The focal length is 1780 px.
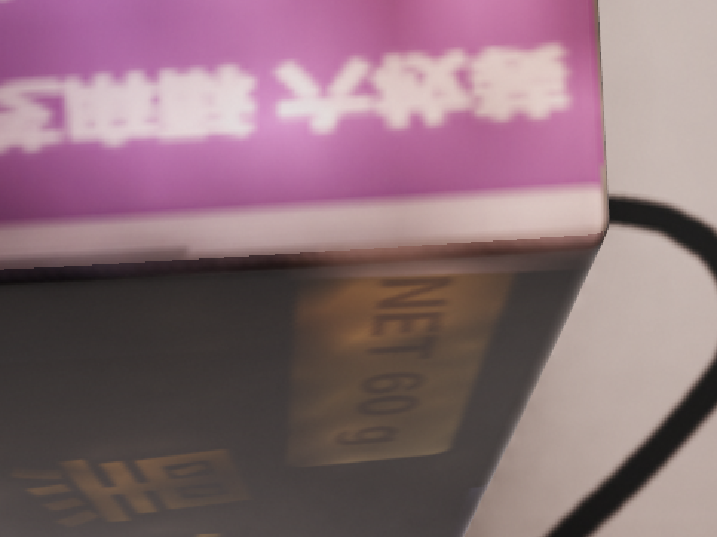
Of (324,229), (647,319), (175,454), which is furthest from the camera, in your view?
(647,319)

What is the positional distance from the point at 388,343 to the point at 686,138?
11.3cm

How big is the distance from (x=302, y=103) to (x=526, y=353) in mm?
20

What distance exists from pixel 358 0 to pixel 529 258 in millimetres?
13

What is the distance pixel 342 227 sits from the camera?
0.238 feet

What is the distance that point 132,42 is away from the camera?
0.075 metres

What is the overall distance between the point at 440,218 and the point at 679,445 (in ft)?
0.370

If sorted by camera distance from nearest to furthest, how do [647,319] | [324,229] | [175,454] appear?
1. [324,229]
2. [175,454]
3. [647,319]

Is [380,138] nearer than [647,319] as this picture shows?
Yes

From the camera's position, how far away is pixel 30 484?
101 millimetres

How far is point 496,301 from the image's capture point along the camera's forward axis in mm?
79

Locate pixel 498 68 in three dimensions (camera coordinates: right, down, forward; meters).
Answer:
(0.006, -0.008, 0.074)

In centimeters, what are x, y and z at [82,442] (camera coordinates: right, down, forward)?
(-1.5, 0.9, 9.4)

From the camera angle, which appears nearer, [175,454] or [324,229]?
[324,229]

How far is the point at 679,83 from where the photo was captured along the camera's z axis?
0.631ft

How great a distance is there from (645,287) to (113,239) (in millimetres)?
119

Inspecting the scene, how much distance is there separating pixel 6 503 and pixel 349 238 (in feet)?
0.133

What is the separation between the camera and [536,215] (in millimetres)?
73

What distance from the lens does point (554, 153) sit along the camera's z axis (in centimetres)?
7.3

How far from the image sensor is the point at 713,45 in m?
0.194

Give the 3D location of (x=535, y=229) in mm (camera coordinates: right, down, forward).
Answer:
(7, -2, 73)

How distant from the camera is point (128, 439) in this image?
94mm
